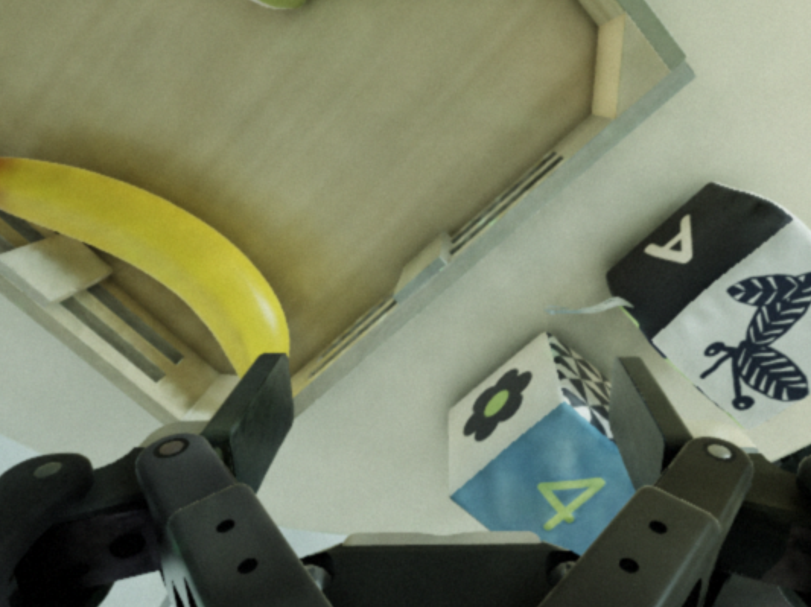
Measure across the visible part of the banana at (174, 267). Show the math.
Real size ≈ 15.4 cm
Edges: (17, 158), (288, 346)
Size in pixels = √((288 - 17)² + (346 - 158)²) = 330 px
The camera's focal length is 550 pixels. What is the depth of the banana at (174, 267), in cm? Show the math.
Depth = focal length · real size / size in pixels = 550 · 15.4 / 330 = 25.7 cm
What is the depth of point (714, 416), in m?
0.338
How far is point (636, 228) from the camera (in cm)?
30.2
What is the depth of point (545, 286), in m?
0.314
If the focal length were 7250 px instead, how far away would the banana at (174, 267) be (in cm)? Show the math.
Depth = focal length · real size / size in pixels = 7250 · 15.4 / 330 = 338.3 cm
